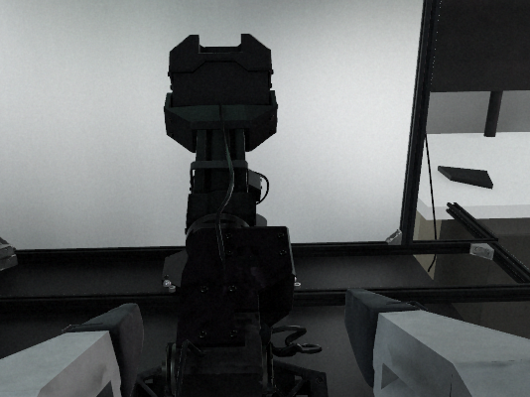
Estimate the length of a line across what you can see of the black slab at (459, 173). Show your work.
Real span: about 14.3 cm
Opposite edges: (437, 169), (491, 180)
Span in the image = sqrt((491 - 437)^2 + (180 - 169)^2) = 55 px
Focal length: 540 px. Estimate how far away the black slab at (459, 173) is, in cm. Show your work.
Depth = focal length * real span / span in the image = 540 * 14.3 / 55 = 140.4 cm
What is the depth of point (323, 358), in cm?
67.5
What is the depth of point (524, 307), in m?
1.355
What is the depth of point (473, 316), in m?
1.400
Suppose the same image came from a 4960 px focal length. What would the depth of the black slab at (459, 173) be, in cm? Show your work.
Depth = focal length * real span / span in the image = 4960 * 14.3 / 55 = 1289.6 cm
